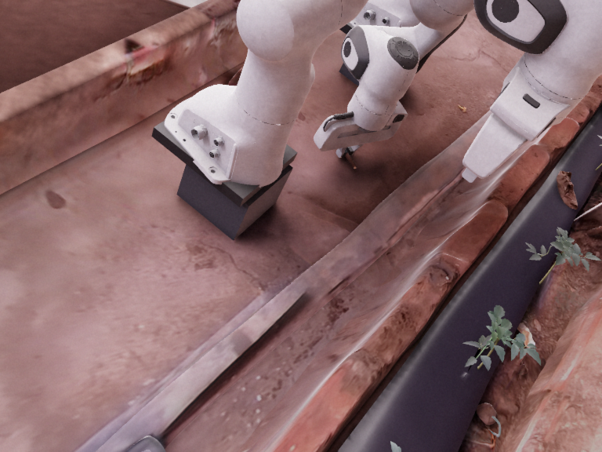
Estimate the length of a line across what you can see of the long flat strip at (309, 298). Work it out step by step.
Real size ≈ 6.9 cm
Endpoints: (293, 281), (319, 309)
Apparent size = √((319 - 293)² + (309 - 281)²) = 38 px
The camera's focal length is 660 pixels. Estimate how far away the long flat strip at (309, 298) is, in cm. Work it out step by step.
Distance from the camera = focal length × real size / apparent size = 660 × 6.9 / 38 = 119.8 cm
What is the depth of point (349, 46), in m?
1.31
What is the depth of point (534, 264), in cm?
127.0
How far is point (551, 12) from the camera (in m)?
0.71
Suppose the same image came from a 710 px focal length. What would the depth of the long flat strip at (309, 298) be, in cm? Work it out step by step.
Distance from the camera = focal length × real size / apparent size = 710 × 6.9 / 38 = 128.9 cm
